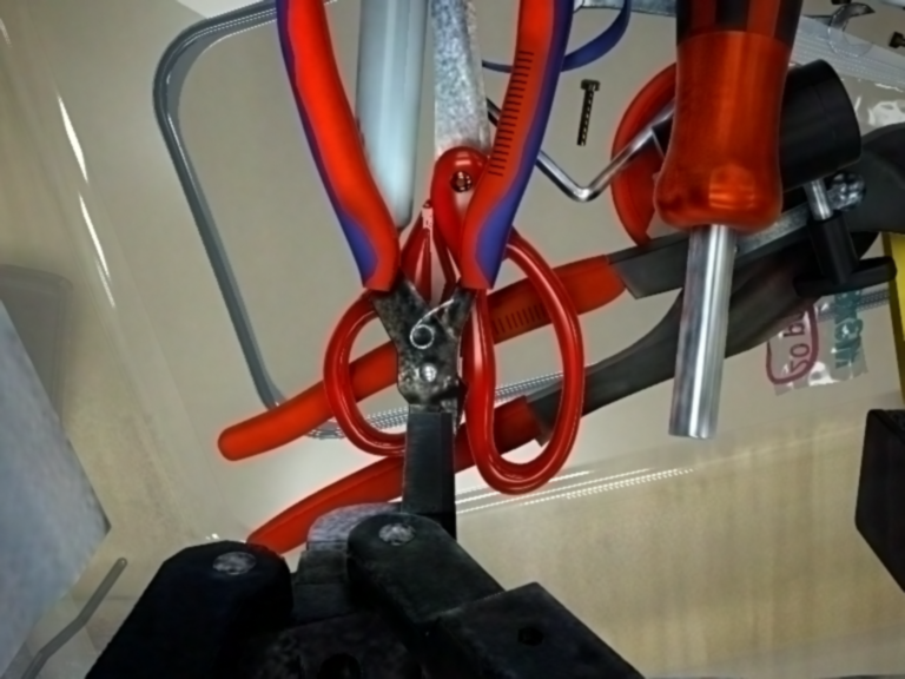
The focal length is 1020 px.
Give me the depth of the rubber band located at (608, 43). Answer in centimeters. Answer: 27 cm
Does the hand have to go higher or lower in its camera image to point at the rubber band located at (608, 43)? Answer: Up
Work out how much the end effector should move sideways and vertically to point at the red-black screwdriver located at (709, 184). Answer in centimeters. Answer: Right: 2 cm; up: 3 cm
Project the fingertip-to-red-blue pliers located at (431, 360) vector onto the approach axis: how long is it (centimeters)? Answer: 10 cm
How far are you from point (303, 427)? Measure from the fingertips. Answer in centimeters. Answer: 15 cm
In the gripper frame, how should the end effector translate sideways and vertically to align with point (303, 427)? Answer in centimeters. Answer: Left: 8 cm; down: 5 cm
